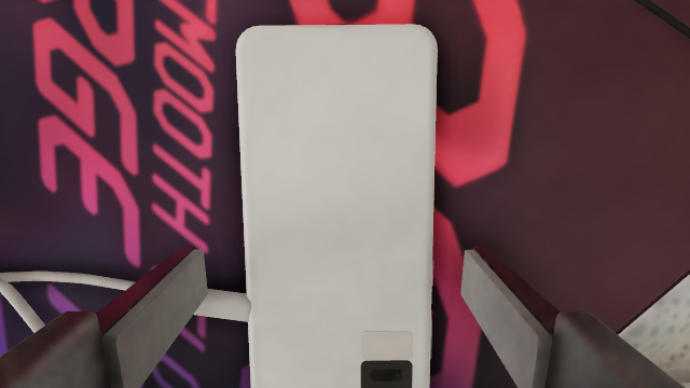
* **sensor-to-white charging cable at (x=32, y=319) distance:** 0.131 meters
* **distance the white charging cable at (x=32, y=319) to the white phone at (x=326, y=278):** 0.109 meters
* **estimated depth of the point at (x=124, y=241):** 0.143 meters
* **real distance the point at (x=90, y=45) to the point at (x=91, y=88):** 0.016 meters
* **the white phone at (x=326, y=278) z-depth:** 0.135 meters
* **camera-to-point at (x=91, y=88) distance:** 0.136 meters
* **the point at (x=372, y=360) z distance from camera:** 0.140 meters
